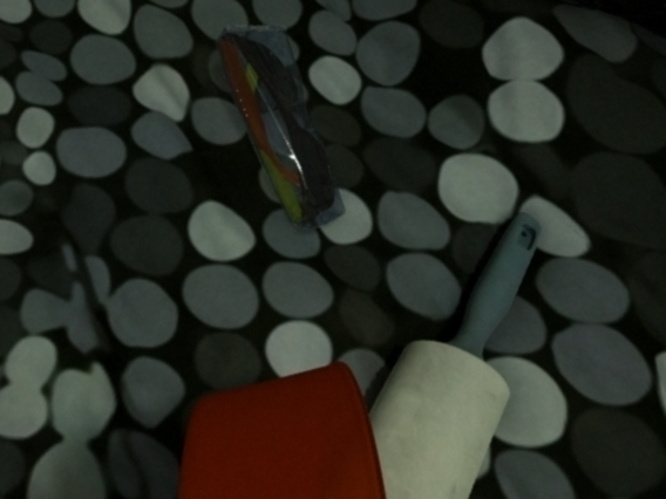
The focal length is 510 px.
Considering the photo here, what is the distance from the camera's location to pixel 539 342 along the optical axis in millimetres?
343

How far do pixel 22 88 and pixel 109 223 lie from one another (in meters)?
0.118

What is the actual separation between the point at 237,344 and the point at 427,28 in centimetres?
29.5

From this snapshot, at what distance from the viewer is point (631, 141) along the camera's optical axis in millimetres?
422

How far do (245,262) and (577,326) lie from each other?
8.50 inches

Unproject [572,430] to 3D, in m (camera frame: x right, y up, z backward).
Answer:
(0.138, -0.108, -0.320)

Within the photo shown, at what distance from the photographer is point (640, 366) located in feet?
1.117

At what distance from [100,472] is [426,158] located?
30.2 centimetres

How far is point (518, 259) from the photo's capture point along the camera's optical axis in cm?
35.0

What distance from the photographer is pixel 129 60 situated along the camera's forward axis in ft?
1.231

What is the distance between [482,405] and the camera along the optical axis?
10.73 inches

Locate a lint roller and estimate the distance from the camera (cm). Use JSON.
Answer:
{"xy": [448, 425], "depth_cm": 26.0}

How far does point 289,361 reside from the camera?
31.0 cm

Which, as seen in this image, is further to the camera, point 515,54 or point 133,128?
point 515,54

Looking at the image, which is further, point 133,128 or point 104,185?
point 133,128

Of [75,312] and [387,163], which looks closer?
[75,312]

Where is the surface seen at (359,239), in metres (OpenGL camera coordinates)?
(0.015, 0.006, -0.363)

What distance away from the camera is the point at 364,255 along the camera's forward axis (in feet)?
1.169
